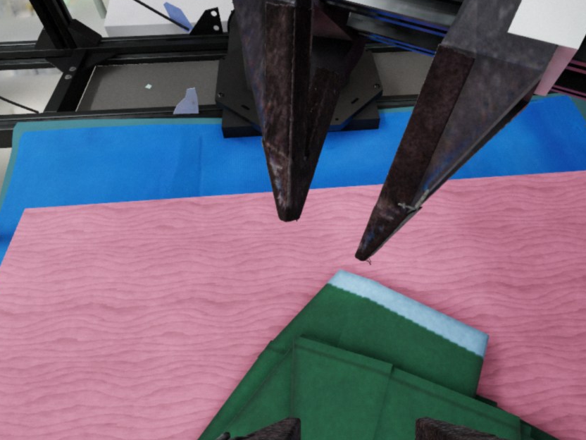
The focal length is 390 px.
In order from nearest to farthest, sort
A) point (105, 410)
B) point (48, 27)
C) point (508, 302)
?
point (105, 410) → point (508, 302) → point (48, 27)

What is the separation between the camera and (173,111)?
0.499 meters

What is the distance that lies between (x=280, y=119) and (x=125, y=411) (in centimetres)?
18.6

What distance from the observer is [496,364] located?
225 mm

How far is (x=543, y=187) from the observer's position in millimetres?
298

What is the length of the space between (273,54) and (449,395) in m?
0.171

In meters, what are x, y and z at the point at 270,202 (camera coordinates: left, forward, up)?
(0.017, 0.299, 0.013)

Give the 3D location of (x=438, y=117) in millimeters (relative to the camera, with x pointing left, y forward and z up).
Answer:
(-38, 101, 27)

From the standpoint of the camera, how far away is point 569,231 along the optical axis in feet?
0.898

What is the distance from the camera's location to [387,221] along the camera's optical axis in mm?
125

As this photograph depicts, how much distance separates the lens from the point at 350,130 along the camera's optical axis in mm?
467

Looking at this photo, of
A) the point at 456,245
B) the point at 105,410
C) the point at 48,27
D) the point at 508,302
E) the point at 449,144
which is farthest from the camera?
the point at 48,27

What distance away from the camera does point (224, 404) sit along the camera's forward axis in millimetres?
215

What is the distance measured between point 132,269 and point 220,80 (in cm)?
31.0

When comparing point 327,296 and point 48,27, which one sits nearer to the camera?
point 327,296

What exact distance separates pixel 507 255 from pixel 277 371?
0.173 meters

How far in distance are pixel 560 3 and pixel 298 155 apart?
0.278 ft

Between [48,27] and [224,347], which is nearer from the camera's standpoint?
[224,347]

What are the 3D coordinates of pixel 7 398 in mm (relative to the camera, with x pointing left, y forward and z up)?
(159, 227, -99)

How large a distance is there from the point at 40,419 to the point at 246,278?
5.25 inches

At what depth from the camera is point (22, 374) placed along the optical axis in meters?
0.234

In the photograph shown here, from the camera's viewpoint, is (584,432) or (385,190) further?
(584,432)

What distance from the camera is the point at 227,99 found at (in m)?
0.475
